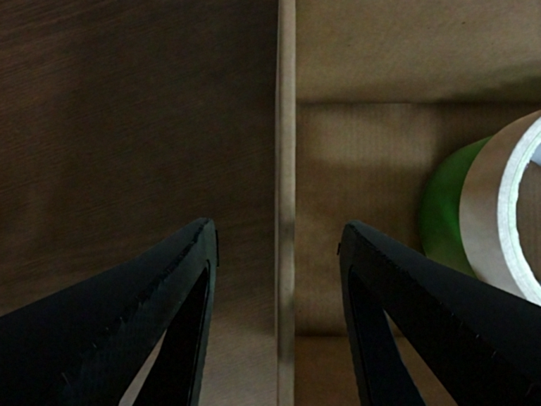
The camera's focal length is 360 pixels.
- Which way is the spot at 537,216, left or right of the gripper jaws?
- right
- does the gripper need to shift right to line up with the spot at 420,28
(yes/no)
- yes
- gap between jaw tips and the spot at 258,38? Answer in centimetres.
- 14.6 centimetres
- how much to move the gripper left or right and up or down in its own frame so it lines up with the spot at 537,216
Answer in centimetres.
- 14.2 centimetres to the right, then 4.7 centimetres down
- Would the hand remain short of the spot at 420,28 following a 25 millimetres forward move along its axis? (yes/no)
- yes
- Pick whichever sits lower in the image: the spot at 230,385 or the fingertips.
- the spot at 230,385
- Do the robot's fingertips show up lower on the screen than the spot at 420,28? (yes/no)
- yes
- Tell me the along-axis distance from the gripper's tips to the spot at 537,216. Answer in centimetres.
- 8.2 centimetres
